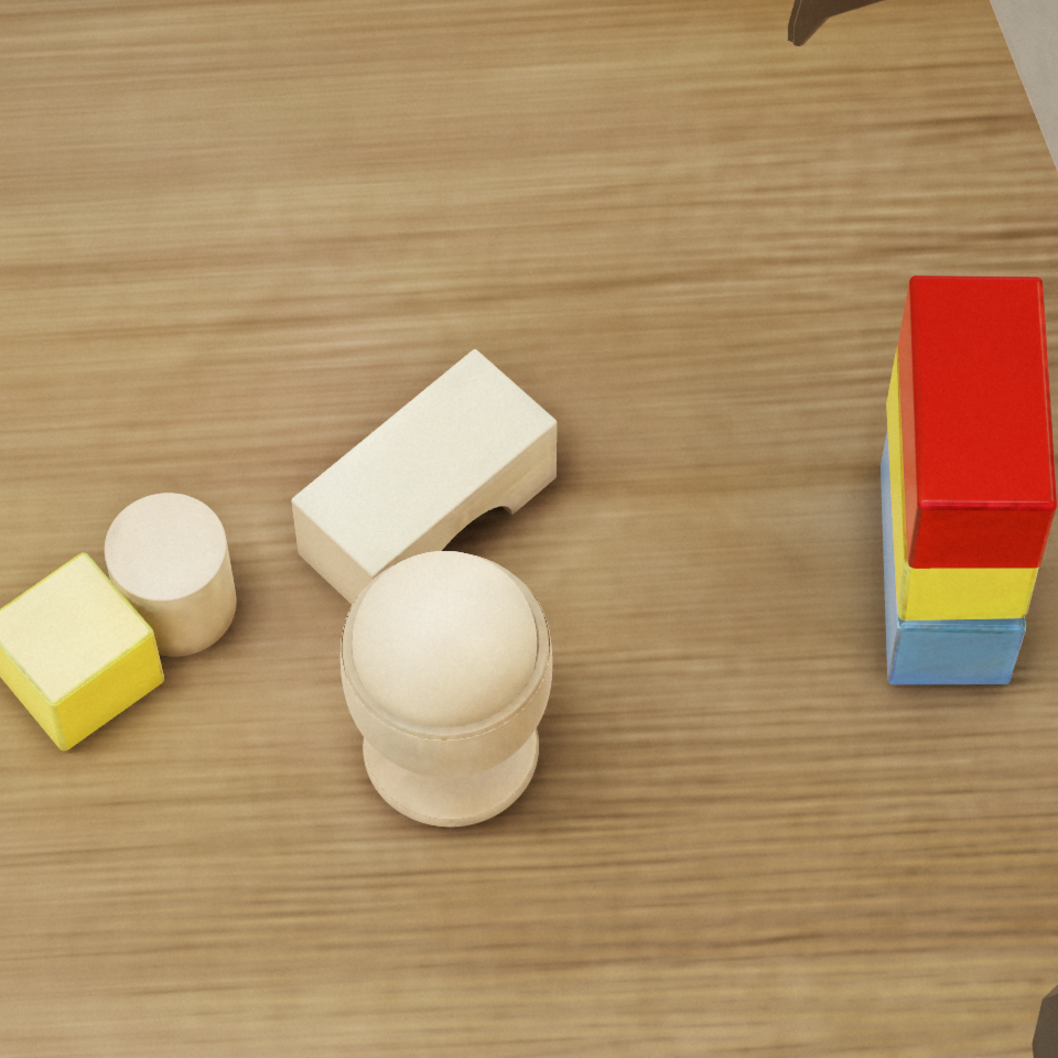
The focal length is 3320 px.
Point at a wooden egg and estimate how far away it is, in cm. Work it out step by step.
Position in the image: (443, 626)
Edge pixels: (352, 639), (536, 639)
Apparent size = 536 - 352 = 184 px
Physical size ≈ 4.1 cm
Depth = focal length × physical size / apparent size = 3320 × 4.1 / 184 = 74.0 cm
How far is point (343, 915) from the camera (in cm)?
77.9
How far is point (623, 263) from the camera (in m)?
0.863
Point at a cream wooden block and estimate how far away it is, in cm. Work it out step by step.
Position in the image: (406, 498)
Edge pixels: (320, 574), (532, 399)
Apparent size = √((532 - 320)² + (574 - 399)²) = 275 px
Physical size ≈ 6.7 cm
Depth = focal length × physical size / apparent size = 3320 × 6.7 / 275 = 80.9 cm
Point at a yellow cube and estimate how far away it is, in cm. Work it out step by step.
Position in the image: (83, 617)
Edge pixels: (30, 588), (119, 712)
Apparent size = √((119 - 30)² + (712 - 588)²) = 153 px
Physical size ≈ 3.8 cm
Depth = focal length × physical size / apparent size = 3320 × 3.8 / 153 = 82.5 cm
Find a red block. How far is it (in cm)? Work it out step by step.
Position in the image: (1001, 354)
Edge pixels: (970, 276), (983, 568)
Apparent size = √((983 - 970)² + (568 - 276)²) = 292 px
Physical size ≈ 6.6 cm
Depth = focal length × physical size / apparent size = 3320 × 6.6 / 292 = 75.0 cm
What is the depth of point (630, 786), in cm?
79.3
